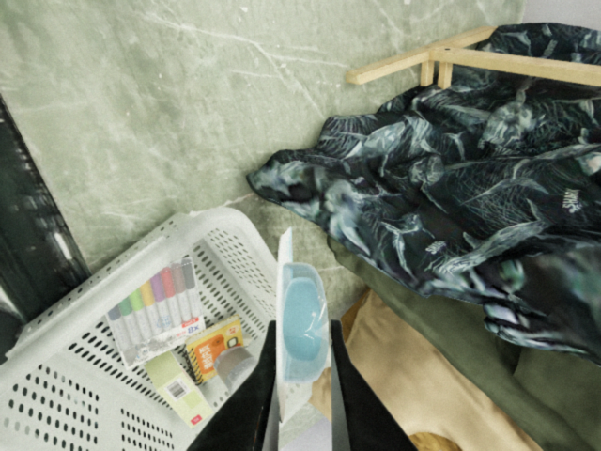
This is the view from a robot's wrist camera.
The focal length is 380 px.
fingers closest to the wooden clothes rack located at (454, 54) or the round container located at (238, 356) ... round container
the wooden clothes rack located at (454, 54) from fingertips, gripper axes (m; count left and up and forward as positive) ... -0.186, 0.140, 0.373
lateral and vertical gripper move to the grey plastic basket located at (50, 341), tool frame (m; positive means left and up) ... 0.183, -0.072
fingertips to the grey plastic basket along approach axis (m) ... 0.100
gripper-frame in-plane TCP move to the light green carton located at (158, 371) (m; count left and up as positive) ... 0.172, -0.218
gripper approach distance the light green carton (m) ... 0.237
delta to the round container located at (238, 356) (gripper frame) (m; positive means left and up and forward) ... 0.084, -0.232, 0.282
